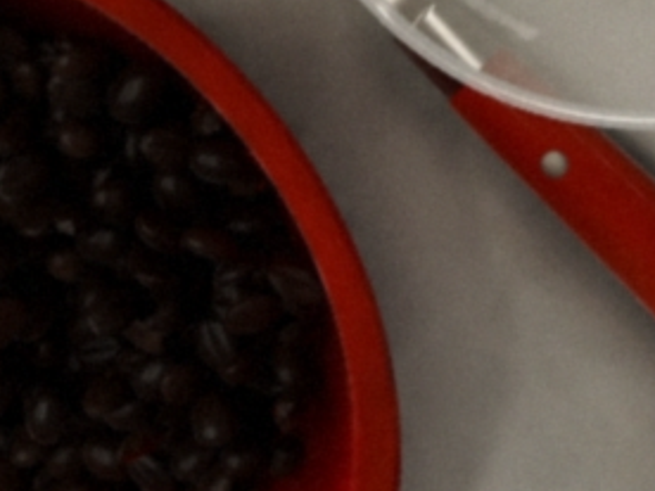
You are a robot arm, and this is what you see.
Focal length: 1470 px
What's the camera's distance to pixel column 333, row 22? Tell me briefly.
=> That's 259mm.
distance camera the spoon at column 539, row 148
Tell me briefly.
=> Somewhere near 242mm.
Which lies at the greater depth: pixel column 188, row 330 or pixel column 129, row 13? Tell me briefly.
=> Looks like pixel column 188, row 330.
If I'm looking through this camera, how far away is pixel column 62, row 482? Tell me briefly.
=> Looks like 290mm.
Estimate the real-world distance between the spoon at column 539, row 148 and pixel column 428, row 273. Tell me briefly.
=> It comes to 38mm.
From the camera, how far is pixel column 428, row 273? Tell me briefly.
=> Somewhere near 270mm.
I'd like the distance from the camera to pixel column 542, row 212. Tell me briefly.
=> Close to 259mm.
